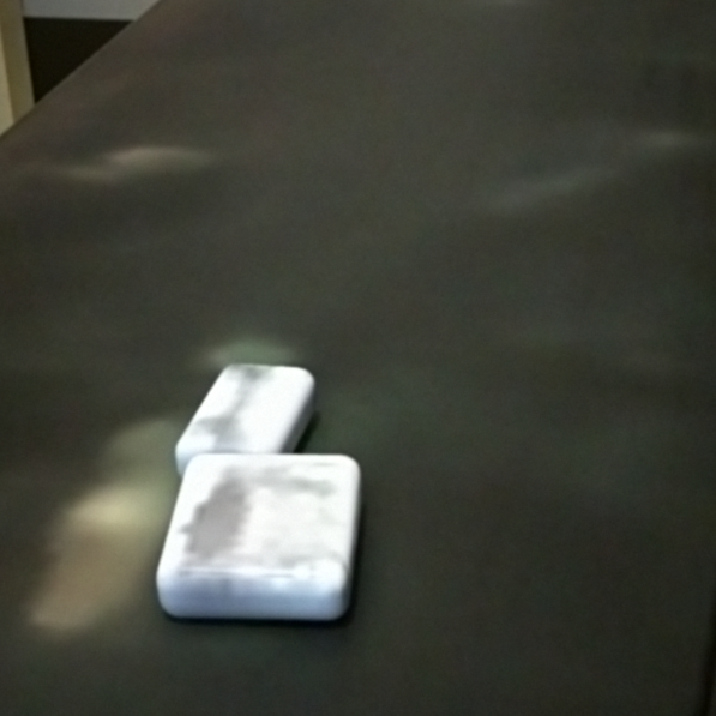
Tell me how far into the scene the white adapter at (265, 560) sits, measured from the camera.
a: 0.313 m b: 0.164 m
a: 0.313 m
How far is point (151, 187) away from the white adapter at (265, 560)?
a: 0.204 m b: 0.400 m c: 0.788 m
a: 0.204 m
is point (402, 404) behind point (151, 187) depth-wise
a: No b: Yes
a: No
